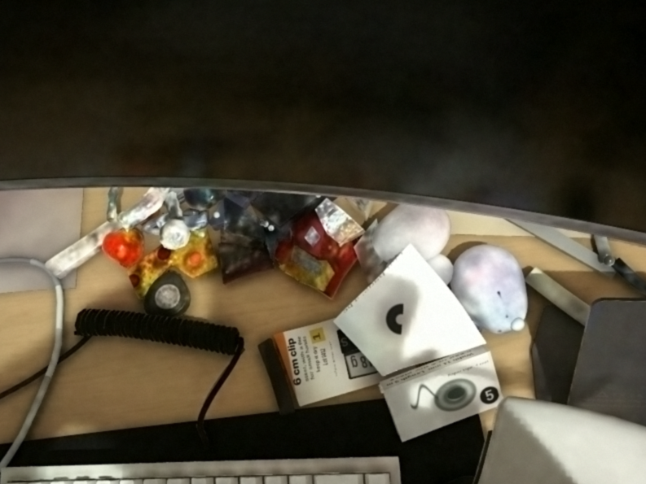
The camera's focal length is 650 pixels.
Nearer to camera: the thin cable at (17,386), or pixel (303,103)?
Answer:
pixel (303,103)
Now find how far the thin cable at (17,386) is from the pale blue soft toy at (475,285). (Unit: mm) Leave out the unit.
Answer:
414
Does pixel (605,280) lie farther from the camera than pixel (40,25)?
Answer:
Yep.
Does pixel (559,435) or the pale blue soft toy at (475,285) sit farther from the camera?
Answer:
pale blue soft toy at (475,285)
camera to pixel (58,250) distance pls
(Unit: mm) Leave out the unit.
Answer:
632
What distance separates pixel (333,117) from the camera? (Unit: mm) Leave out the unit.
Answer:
410
